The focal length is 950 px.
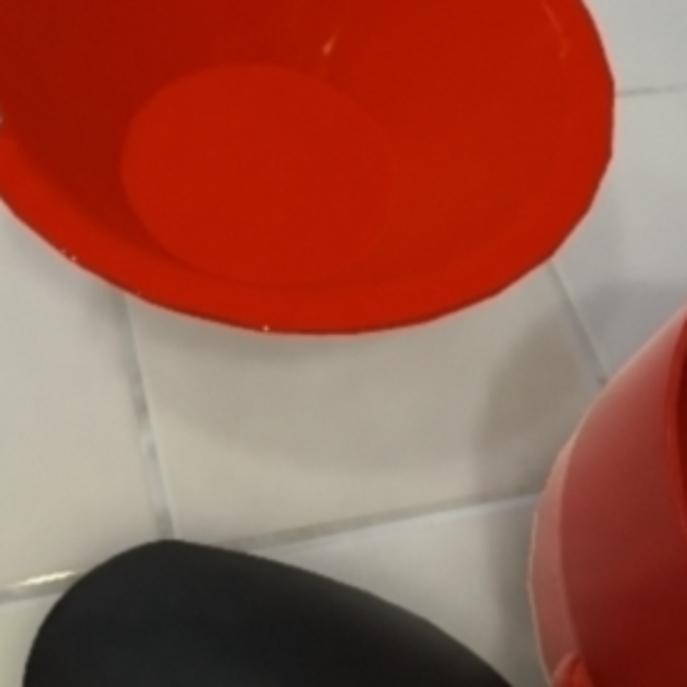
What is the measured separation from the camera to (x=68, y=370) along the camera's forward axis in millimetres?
210

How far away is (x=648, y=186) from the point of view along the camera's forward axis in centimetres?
27.4

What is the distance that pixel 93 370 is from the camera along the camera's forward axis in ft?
0.693

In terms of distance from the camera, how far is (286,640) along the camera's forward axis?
6.52 inches

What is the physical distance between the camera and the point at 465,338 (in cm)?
23.6

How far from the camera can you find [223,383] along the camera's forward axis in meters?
0.217

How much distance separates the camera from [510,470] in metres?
0.222
